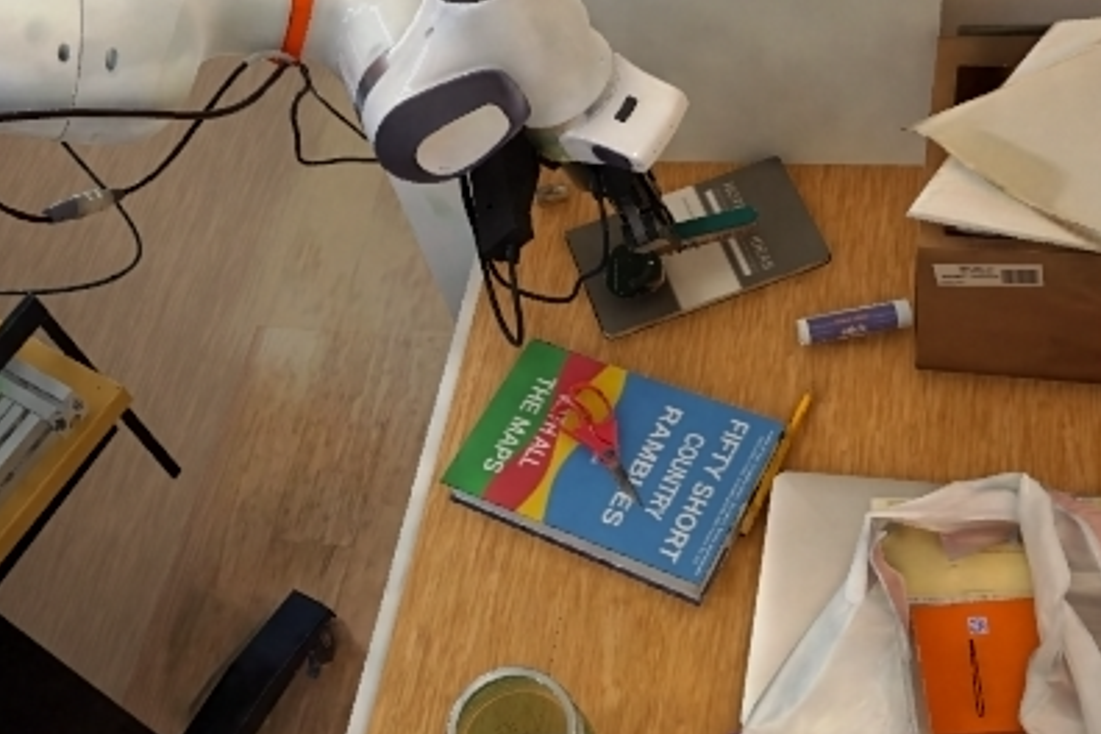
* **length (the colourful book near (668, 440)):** 23.8cm
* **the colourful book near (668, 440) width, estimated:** 15.9cm
